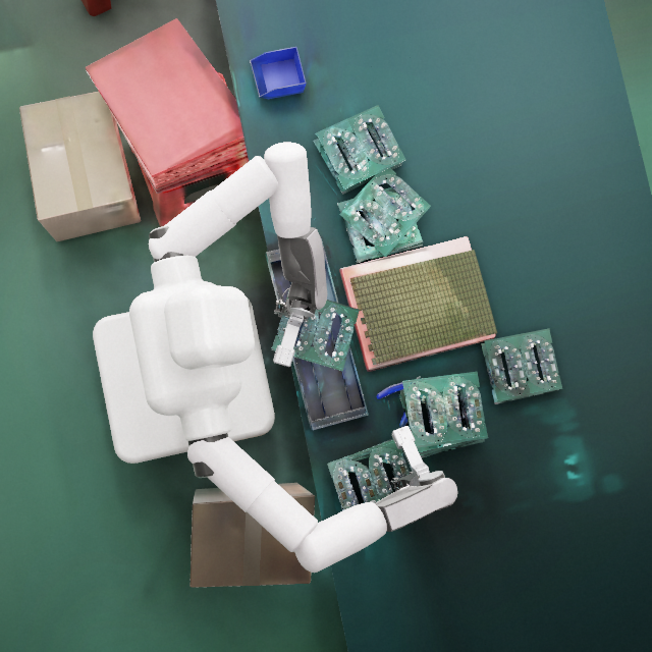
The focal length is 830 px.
From the stacked board panel at pixel <447, 387> to pixel <269, 356> it is 3 feet.
From where the picture was taken, the red tray at pixel <162, 109> is about 8 feet away.
Straight-line distance, the green circuit board panel at pixel <325, 318> to the red tray at pixel <162, 109>: 3 feet.
Of the two, the shut cardboard carton at pixel <83, 137> and the green circuit board panel at pixel <325, 318>, the one nearest the camera is the green circuit board panel.
In this image, the depth of the stacked board panel at pixel <447, 387> is roughly 7 feet.
